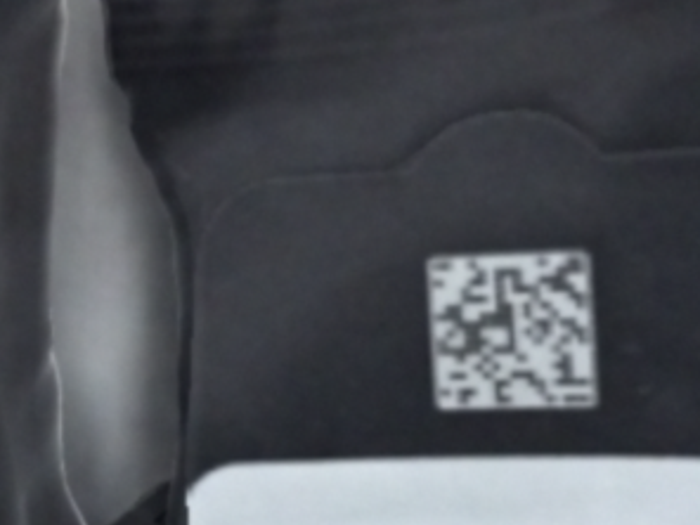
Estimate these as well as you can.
[request] Is distance camera to the point at (658, 277) smaller than 14 centimeters?
[reply] Yes.
[request] Tell me how far into the scene the point at (474, 86) sits, measured from the camera. [centimetres]
[reply] 7.6
[request] Give me the range from the camera to the point at (575, 389). [centimetres]
[reply] 7.4
[request] i need the depth for the point at (67, 310)
[centimetres]
[reply] 12.8
[request] What is the Euclidean distance between the point at (180, 469) and the point at (67, 310) in centimetres?
[reply] 4.8
